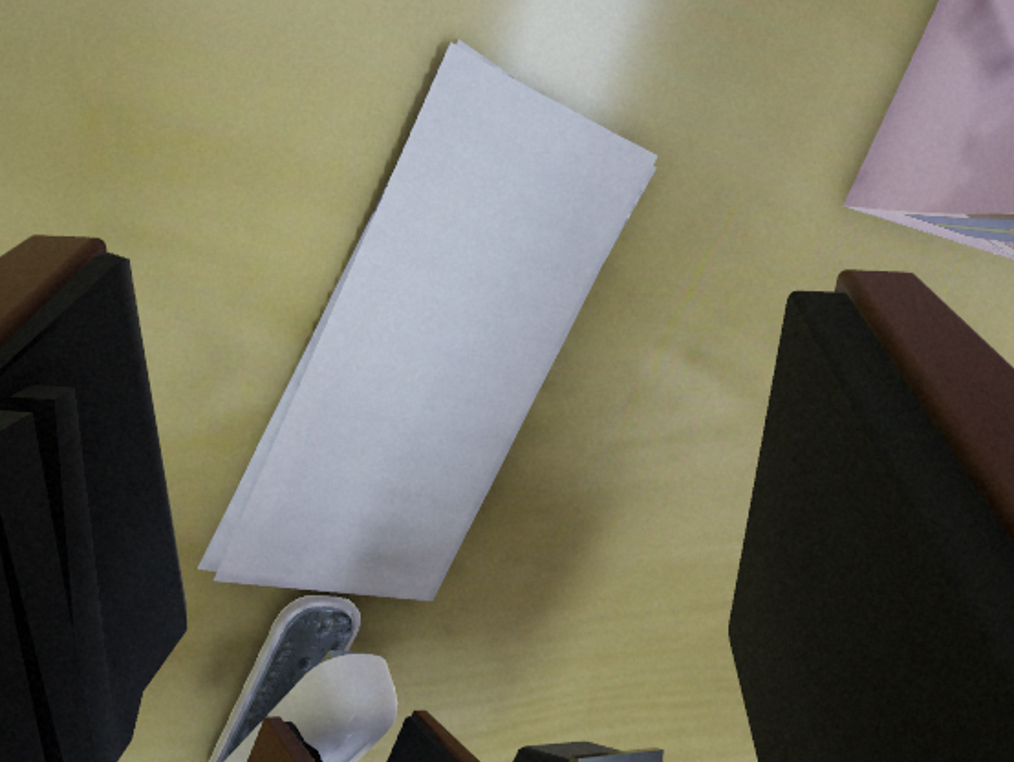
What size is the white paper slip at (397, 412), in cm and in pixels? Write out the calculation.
Actual size ≈ 13.6 cm
Edge pixels: (309, 589), (553, 100)
Size in the image = √((553 - 309)² + (589 - 100)²) = 546 px
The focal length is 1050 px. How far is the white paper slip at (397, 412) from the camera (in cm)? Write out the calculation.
Depth = focal length · actual size / size in the image = 1050 · 13.6 / 546 = 26.2 cm
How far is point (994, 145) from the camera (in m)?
0.293
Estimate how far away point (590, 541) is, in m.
0.337
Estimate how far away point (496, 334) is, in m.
0.267
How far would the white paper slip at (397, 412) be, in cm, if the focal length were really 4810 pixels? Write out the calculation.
Depth = focal length · actual size / size in the image = 4810 · 13.6 / 546 = 119.8 cm
